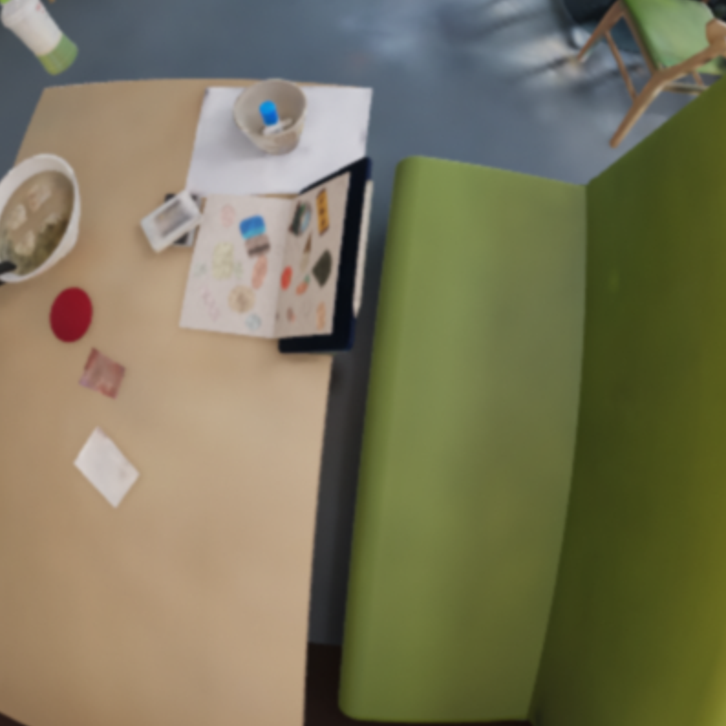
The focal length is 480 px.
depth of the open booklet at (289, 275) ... 27 in
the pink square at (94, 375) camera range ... 28 in
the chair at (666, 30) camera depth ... 42 in
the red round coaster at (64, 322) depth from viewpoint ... 28 in
